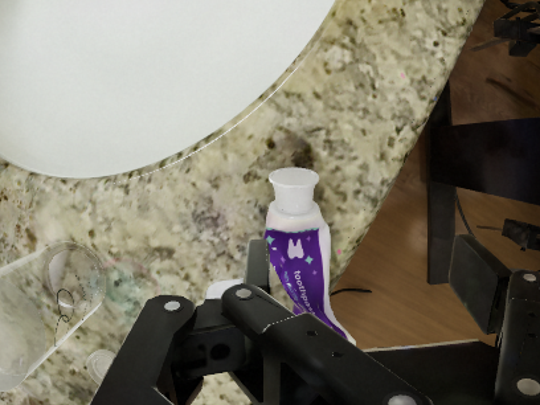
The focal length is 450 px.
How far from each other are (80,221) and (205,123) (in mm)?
135

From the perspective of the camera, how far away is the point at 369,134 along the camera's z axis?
0.30 meters

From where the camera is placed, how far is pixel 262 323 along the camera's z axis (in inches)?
4.00

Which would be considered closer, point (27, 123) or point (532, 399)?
point (532, 399)

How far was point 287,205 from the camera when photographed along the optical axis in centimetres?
27.3

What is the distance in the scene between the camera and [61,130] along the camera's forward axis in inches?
15.42

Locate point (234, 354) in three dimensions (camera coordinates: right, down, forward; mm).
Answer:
(-9, 40, 114)

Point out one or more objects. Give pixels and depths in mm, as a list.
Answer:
- clear bottle (23, 295): 202 mm

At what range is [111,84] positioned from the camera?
41.4 centimetres

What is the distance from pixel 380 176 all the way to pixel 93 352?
25.1 centimetres

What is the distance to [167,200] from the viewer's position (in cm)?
30.2

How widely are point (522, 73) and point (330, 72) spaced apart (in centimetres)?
108.7

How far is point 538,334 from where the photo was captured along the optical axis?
8.3 cm

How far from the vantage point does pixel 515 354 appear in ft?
0.26

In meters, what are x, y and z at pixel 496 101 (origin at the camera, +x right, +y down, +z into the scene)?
(0.625, -0.277, 1.110)

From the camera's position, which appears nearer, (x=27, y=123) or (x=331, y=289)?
(x=331, y=289)

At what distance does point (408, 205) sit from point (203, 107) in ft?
2.86
